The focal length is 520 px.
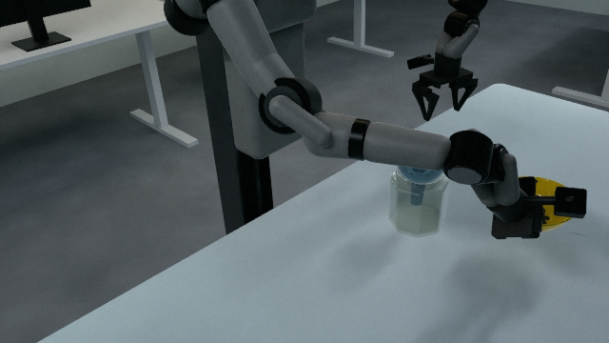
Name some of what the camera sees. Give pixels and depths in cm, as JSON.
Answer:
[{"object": "clear jar", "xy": [413, 212], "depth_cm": 102.5}]

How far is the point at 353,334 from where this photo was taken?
858 mm

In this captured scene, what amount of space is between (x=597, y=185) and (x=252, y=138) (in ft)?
2.607

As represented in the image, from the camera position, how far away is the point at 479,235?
3.472 ft

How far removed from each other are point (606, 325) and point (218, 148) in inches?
35.44

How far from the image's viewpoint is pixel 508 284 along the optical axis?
3.082ft

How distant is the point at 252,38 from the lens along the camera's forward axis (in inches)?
31.60

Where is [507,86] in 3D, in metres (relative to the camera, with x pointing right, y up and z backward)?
(0.663, 0.278, -1.691)

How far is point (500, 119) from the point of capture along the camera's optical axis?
4.897 ft

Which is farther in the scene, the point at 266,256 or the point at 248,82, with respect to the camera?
the point at 266,256

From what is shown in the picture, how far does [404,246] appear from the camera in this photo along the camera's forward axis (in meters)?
1.041

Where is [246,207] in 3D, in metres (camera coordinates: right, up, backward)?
(-0.149, -0.092, -1.343)

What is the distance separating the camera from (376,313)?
0.894m

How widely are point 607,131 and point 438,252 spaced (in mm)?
732

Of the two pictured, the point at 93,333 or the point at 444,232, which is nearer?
the point at 93,333

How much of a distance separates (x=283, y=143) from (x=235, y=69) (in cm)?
20.8

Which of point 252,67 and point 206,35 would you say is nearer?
point 252,67

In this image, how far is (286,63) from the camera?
1.093m
